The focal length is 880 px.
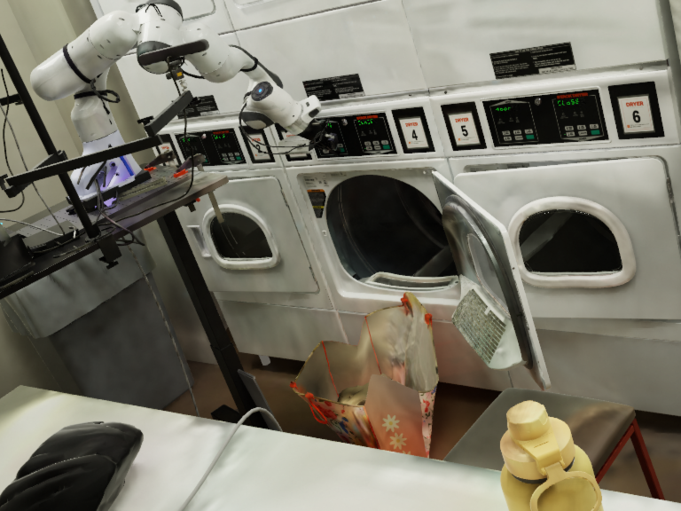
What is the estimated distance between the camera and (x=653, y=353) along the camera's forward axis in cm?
239.7

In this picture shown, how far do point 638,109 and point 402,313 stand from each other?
1.150 m

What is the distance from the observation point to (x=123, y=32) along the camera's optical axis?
231.8 cm

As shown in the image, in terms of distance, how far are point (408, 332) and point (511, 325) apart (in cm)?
74.3

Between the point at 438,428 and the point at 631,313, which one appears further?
the point at 438,428

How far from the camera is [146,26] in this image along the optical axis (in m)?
2.324

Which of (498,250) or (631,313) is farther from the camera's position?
(631,313)

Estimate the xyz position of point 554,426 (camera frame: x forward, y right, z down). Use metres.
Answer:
(0.853, 0.209, 0.167)

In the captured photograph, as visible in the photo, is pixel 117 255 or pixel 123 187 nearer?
pixel 117 255

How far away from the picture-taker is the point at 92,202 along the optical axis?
2526mm

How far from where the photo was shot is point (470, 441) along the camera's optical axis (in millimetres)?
1963

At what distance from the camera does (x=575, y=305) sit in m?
2.443

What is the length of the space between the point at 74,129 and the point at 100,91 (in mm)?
1261

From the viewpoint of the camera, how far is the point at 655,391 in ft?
8.064

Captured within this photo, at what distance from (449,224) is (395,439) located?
735mm

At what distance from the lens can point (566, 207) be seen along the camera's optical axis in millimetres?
2293

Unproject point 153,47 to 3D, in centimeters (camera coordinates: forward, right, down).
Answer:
(229.1, -47.8, -53.4)
